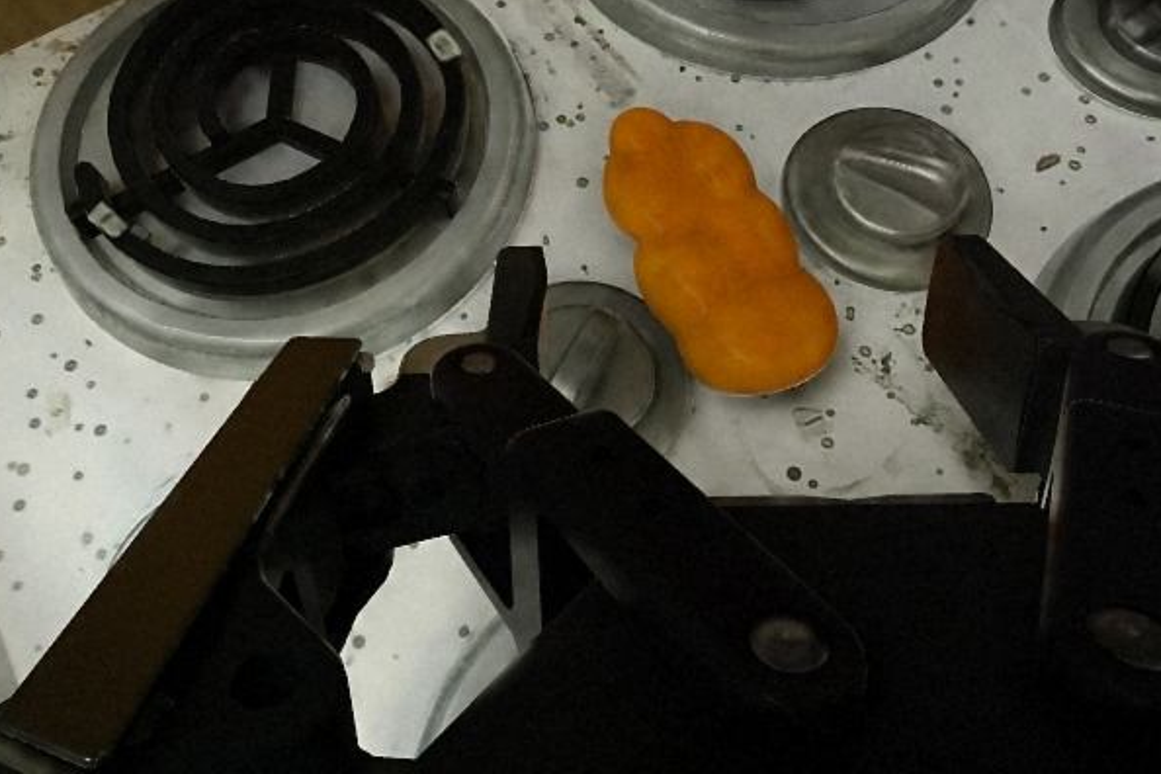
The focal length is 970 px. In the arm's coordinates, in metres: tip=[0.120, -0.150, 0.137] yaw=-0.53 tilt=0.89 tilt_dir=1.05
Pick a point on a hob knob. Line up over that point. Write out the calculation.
Hob knob: pixel (919, 204)
Where the gripper would land: (690, 399)
Offset right in the image ≈ 0.059 m
Offset up in the image ≈ 0.047 m
Image right, in the arm's axes = (cos(yaw), sin(yaw)) = (cos(-0.53), sin(-0.53)) = (0.863, -0.506)
Image up, in the arm's axes = (-sin(yaw), cos(yaw)) = (0.506, 0.863)
Move = offset right × image right + offset up × image up = 0.059 × (0.863, -0.506) + 0.047 × (0.506, 0.863) = (0.075, 0.011) m
Goal = tip + move = (0.120, -0.150) + (0.075, 0.011) = (0.195, -0.139) m
Length of the move = √(0.075² + 0.011²) = 0.076 m
Lined up to begin with (within 0.02 m)? 0.076 ≥ 0.02, so no
